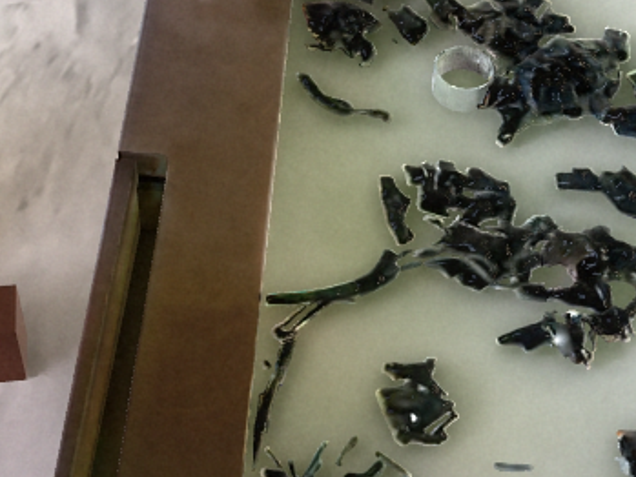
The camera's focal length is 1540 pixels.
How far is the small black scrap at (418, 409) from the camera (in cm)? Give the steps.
Physical span ~ 4.5 cm
Edges: (400, 362), (433, 445)
Apparent span = sqrt((433 - 400)**2 + (445 - 362)**2) = 89 px
Depth = focal length * physical span / apparent span = 1540 * 4.5 / 89 = 77.9 cm
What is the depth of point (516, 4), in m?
0.93
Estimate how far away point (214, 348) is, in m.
0.78
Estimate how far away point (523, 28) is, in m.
0.93
